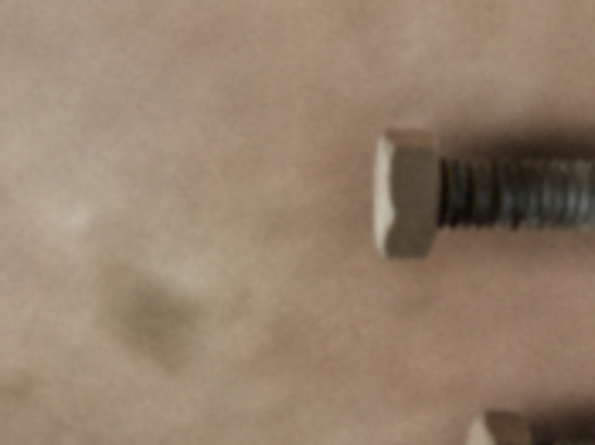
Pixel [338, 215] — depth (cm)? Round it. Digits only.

13

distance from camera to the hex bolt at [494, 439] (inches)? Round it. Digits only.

5

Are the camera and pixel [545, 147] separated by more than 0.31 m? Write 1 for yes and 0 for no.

0

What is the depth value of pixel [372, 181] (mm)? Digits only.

129

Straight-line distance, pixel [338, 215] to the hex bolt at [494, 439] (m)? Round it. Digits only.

0.04

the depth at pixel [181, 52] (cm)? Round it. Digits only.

13

